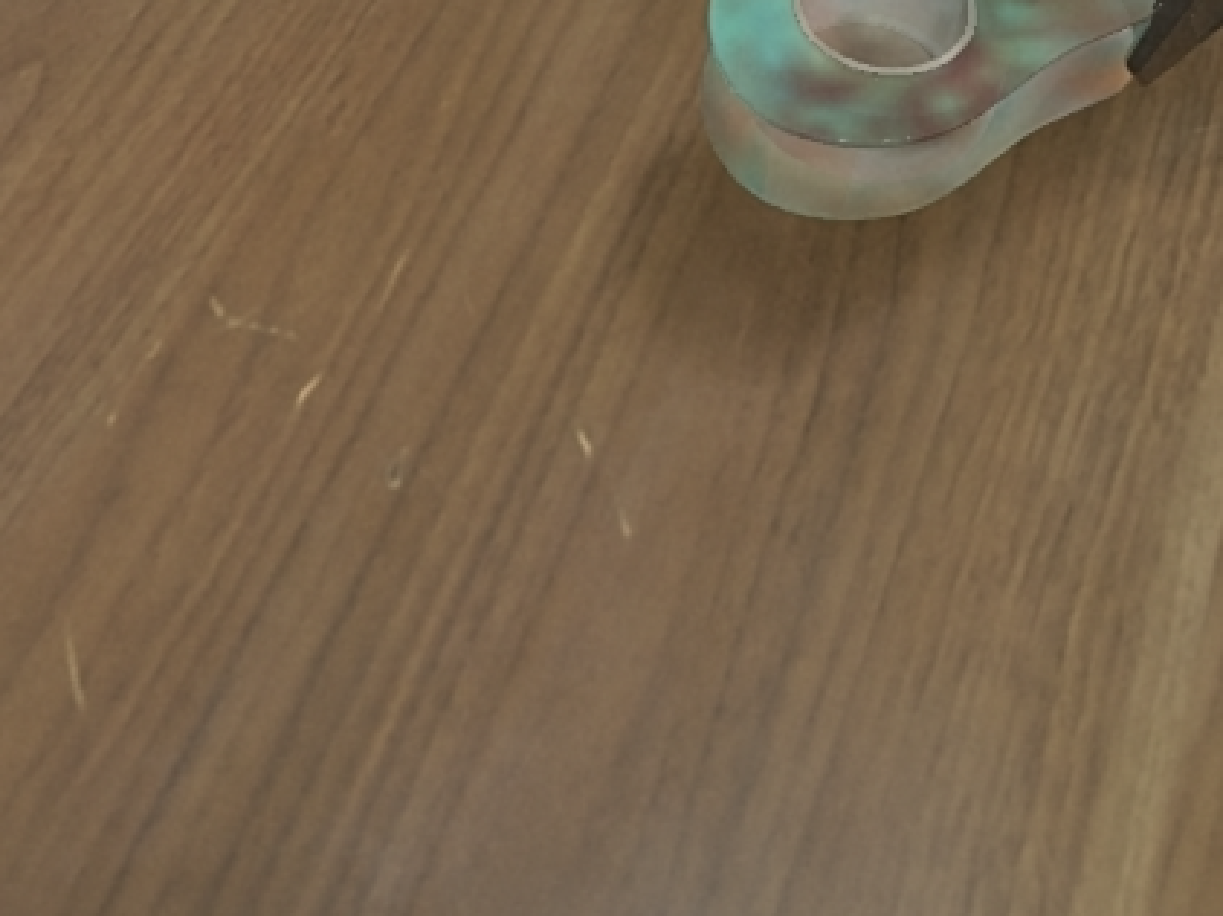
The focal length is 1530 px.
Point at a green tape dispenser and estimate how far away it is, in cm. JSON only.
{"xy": [867, 27], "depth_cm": 26.4}
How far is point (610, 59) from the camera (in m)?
0.341
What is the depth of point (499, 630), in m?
0.266
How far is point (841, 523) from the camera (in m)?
0.282
